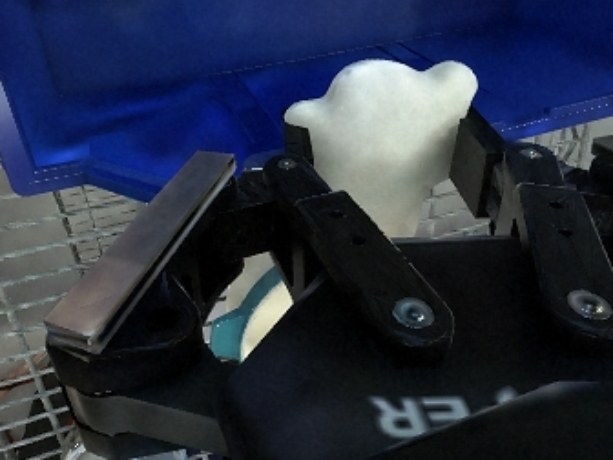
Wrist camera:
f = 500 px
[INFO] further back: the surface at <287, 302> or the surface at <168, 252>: the surface at <287, 302>
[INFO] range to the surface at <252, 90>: 28.7 centimeters
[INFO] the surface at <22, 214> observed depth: 99.2 centimeters
